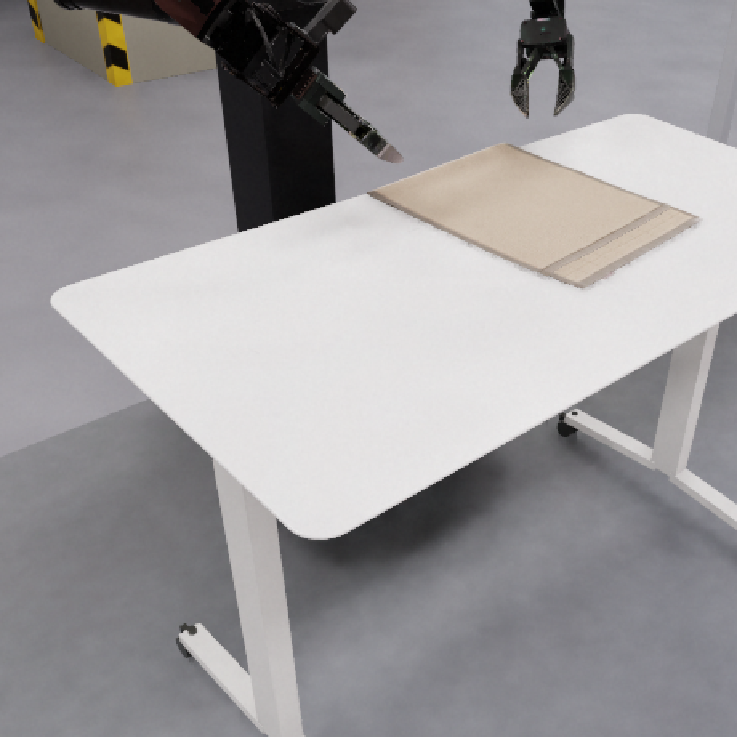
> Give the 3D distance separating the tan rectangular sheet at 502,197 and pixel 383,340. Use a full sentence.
The actual distance between the tan rectangular sheet at 502,197 and pixel 383,340 is close to 0.46 meters.
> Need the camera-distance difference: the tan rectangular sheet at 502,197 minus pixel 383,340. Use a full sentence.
Taking pixel 383,340 as the reference, the tan rectangular sheet at 502,197 is farther away by 0.33 meters.
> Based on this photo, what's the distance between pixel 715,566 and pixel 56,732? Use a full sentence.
As the crow flies, pixel 715,566 to pixel 56,732 is 1.29 meters.
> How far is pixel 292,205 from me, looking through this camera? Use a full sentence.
In this image, the depth of pixel 292,205 is roughly 1.93 meters.
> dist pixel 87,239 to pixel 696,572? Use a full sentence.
The real-world distance between pixel 87,239 and pixel 696,572 is approximately 2.15 meters.
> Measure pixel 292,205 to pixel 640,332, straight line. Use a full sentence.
Pixel 292,205 and pixel 640,332 are 0.96 meters apart.
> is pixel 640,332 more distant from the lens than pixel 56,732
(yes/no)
No
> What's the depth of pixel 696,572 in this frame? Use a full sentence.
Relative to the camera, pixel 696,572 sits at a depth of 1.85 meters.
